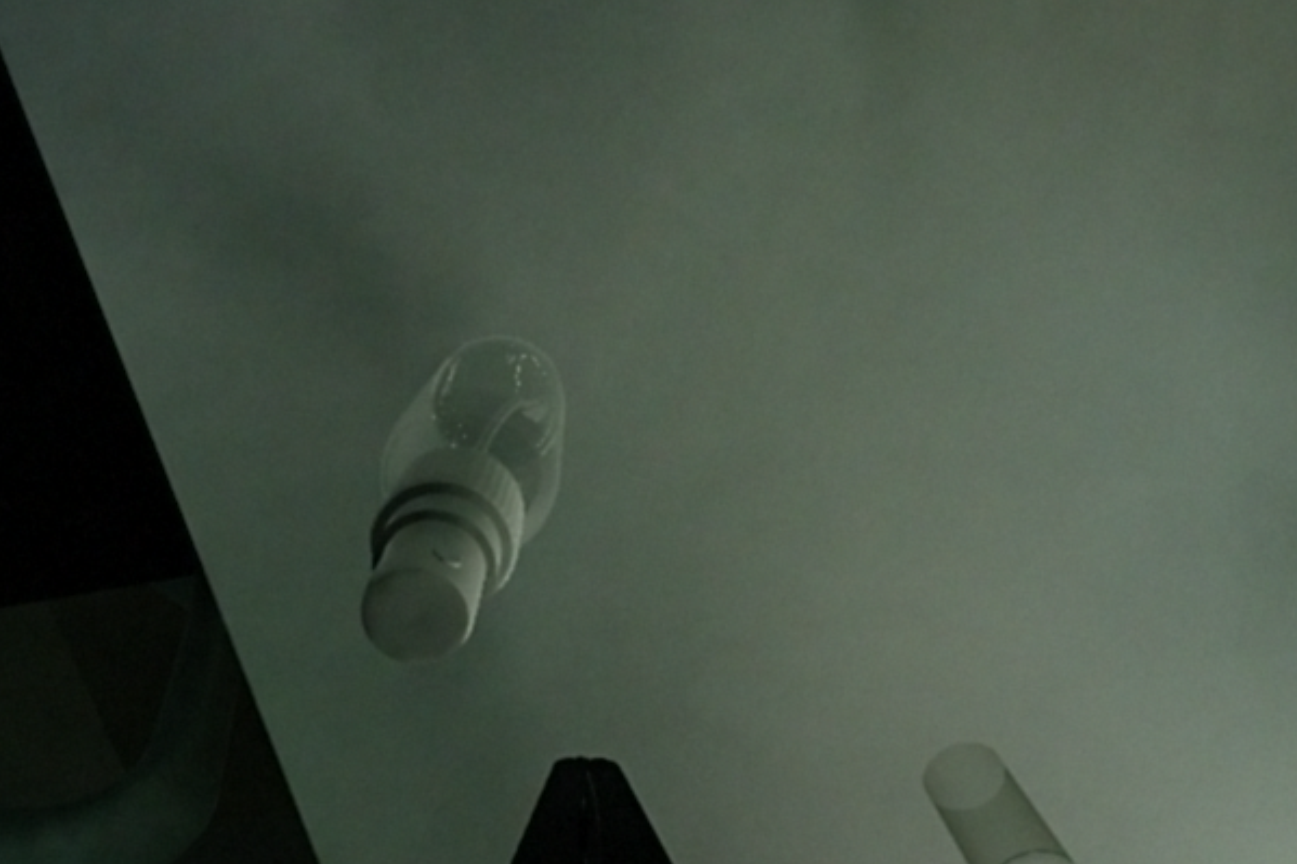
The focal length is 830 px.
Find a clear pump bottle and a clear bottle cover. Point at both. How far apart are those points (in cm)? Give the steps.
Clear pump bottle: at (488, 488), depth ≈ 12.0 cm
Clear bottle cover: at (960, 789), depth ≈ 22.6 cm
Difference in the image plane ≈ 14.5 cm
Depth difference = 22.6 − 12.0 = 10.6 cm
Distance = √(difference in the image plane² + depth difference²) = √(14.5² + 10.6²) = 18.0 cm
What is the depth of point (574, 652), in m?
0.231
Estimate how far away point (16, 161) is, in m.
0.437
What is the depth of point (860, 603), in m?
0.227
